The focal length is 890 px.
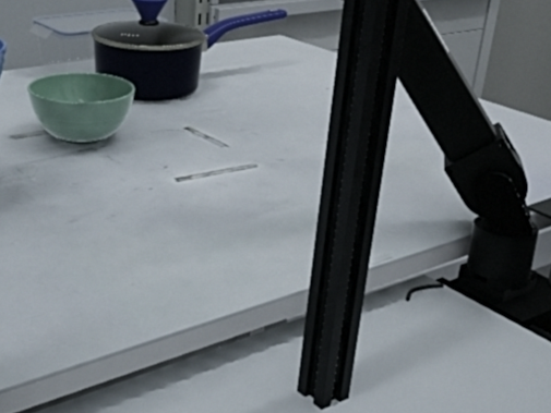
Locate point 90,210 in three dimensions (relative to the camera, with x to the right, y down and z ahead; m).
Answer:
(-0.188, 0.004, 0.884)

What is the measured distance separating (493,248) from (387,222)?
105 millimetres

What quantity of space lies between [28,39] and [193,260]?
47.06 inches

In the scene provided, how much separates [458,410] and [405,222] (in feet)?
0.822

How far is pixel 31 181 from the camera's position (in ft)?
3.086

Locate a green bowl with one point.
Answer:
(107, 96)

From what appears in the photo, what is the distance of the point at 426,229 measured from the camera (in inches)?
35.98

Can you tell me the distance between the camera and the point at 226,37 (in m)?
2.089

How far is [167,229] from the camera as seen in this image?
2.823 ft

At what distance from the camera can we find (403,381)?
749 millimetres

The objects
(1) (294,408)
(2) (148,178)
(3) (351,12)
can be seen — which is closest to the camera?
(3) (351,12)

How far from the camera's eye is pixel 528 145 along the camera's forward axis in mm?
1183

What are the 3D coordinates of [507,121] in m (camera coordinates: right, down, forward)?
(0.316, -0.116, 1.272)

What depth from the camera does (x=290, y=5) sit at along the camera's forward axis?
2.129 meters

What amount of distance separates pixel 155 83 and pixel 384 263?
51.2cm

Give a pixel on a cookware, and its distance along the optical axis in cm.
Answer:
[148, 31], 122.5 cm

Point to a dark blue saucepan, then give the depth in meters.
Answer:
(169,71), 1.215 meters

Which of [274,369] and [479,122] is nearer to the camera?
[274,369]

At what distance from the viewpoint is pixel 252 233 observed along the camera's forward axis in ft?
2.849

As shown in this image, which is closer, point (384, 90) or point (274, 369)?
point (384, 90)
